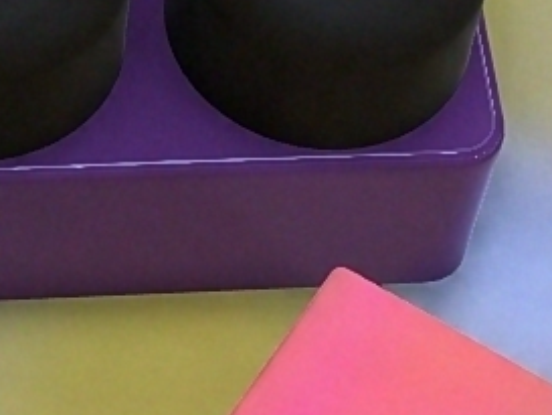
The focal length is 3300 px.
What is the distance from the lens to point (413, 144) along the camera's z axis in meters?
0.299

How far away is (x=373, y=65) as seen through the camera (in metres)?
0.288

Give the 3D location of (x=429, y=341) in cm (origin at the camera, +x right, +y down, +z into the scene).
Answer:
(1.1, 1.0, 23.7)

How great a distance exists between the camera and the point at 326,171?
0.975 ft

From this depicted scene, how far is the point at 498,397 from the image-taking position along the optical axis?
235mm

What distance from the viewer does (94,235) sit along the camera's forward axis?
30.2 centimetres

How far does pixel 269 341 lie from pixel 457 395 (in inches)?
3.03

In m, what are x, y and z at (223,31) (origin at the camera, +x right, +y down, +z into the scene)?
(-0.005, -0.015, 0.290)

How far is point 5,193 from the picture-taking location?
29.4 cm

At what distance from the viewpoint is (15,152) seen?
0.959 ft

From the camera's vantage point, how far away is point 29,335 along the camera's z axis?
30.8 centimetres

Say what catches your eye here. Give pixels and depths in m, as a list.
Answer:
- small purple brick (57, 31): 0.282 m
